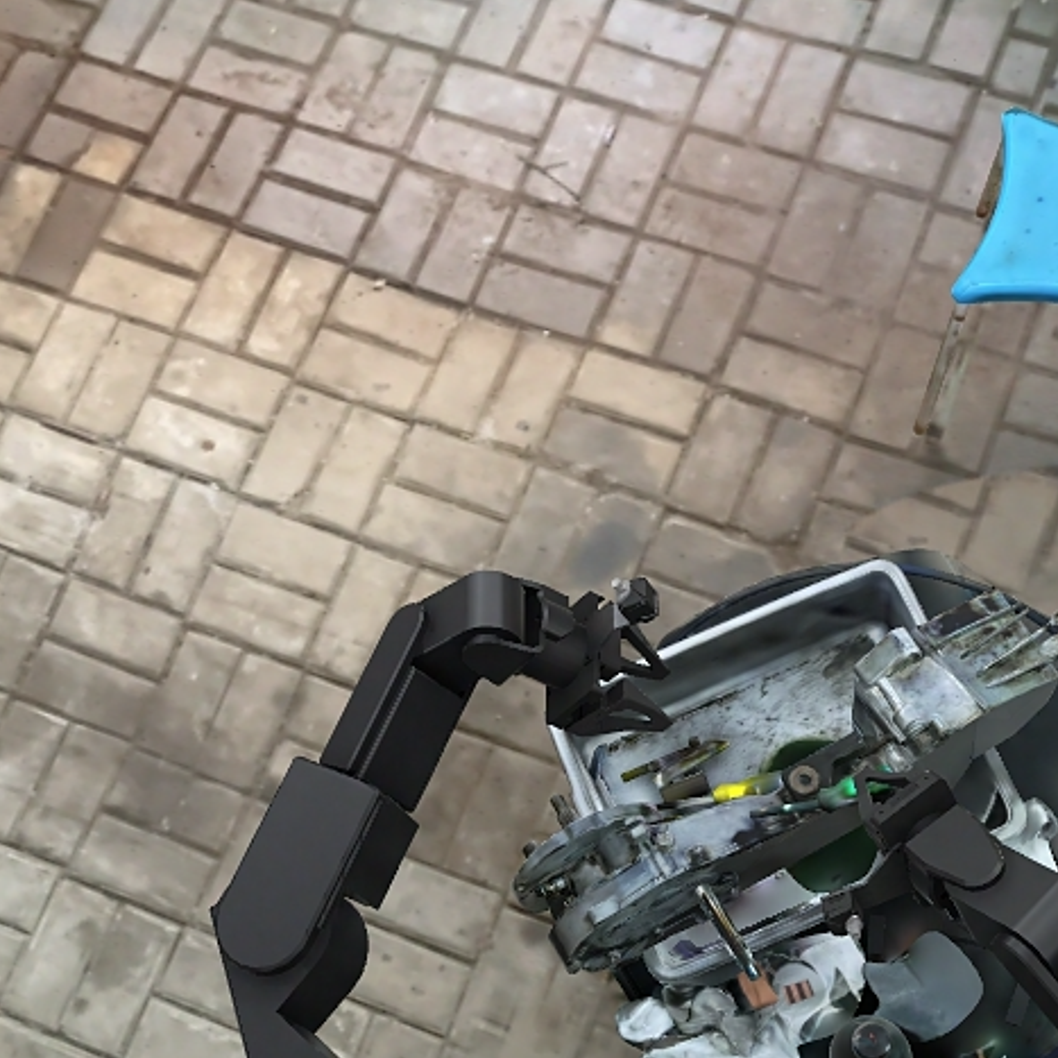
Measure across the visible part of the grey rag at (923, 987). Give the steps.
Actual size ~ 8.0 cm
Edges: (906, 951), (945, 1032)
Size in the image = sqrt((945 - 906)**2 + (1032 - 951)**2) = 90 px
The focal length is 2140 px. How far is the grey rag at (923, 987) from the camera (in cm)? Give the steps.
Depth = focal length * actual size / size in the image = 2140 * 8.0 / 90 = 190.2 cm
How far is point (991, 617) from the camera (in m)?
1.849
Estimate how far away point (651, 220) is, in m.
3.312
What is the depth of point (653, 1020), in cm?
200.1
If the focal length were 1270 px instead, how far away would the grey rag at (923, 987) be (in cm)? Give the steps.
Depth = focal length * actual size / size in the image = 1270 * 8.0 / 90 = 112.9 cm
